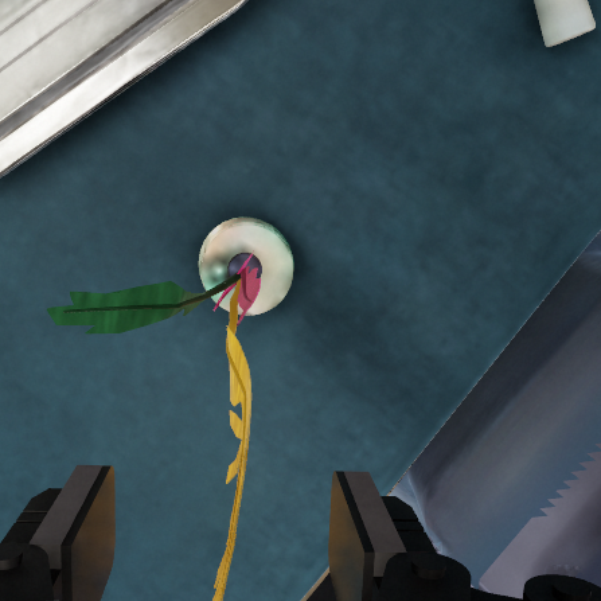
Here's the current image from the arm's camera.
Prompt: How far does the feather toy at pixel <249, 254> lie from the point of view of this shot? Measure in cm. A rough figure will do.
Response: about 31 cm

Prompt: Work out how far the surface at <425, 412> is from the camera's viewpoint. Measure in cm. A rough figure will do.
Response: about 34 cm

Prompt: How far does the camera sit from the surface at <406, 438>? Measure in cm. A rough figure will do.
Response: about 34 cm

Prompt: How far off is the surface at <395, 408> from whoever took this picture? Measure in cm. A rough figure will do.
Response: about 34 cm

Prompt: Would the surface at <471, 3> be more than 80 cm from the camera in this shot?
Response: no

